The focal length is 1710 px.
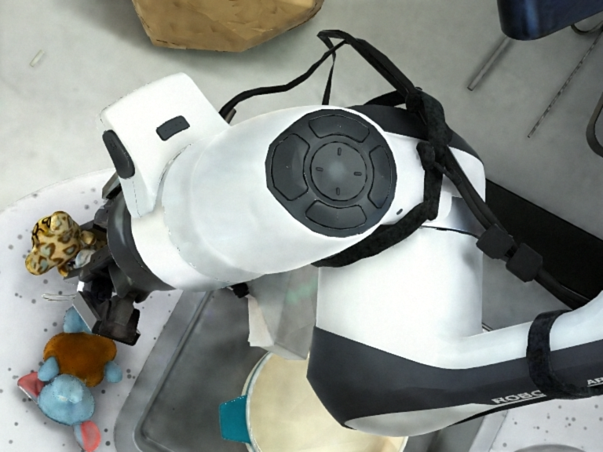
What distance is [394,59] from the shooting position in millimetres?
1880

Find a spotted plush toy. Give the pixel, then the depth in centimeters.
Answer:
(61, 246), 117.1 centimeters

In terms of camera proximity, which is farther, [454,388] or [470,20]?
[470,20]

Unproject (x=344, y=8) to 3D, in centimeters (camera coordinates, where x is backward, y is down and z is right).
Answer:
(-187.6, -23.9, 4.7)

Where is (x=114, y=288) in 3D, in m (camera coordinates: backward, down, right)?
(-1.153, 0.042, -0.126)

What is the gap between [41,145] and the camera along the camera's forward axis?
5.894ft

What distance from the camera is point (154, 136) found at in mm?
1006

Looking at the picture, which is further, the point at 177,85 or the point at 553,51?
the point at 553,51

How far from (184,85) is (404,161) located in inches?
6.66

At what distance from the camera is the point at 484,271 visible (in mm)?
1869

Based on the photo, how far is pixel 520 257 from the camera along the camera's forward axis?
940 mm

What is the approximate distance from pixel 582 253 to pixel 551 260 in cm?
3.5

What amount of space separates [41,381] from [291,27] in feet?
2.23

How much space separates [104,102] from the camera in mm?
1815

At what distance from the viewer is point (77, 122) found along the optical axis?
1.81 metres

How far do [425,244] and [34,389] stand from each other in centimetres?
37.0

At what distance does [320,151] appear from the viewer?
89.1 centimetres

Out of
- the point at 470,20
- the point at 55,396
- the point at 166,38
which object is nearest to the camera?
the point at 55,396
